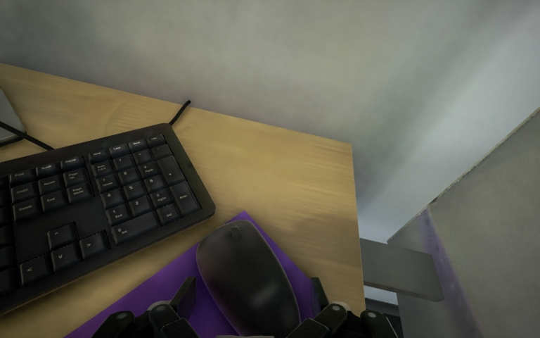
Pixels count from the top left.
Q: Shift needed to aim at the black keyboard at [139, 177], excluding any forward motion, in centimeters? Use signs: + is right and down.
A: -12.0, -8.1
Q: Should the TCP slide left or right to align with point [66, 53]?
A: left
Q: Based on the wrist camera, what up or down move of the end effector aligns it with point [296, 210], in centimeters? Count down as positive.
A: -4.1
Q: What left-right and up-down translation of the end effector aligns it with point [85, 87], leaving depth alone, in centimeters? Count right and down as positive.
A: -26.7, -20.8
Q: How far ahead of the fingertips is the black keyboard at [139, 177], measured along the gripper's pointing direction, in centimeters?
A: 5.3
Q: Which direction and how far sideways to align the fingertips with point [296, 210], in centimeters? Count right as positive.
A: 4.3
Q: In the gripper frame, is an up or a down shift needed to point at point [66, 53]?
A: up
